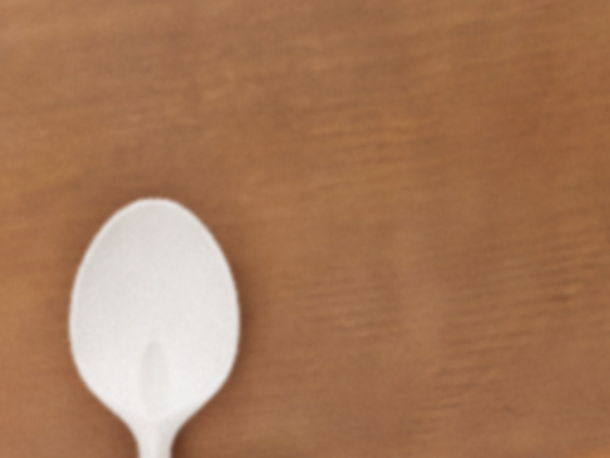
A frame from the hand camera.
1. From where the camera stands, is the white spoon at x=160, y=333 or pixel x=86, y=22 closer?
The nearer one is pixel x=86, y=22.
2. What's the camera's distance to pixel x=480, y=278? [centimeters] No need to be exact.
Around 19 cm.
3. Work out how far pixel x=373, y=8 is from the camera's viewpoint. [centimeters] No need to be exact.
I'd estimate 16 cm.
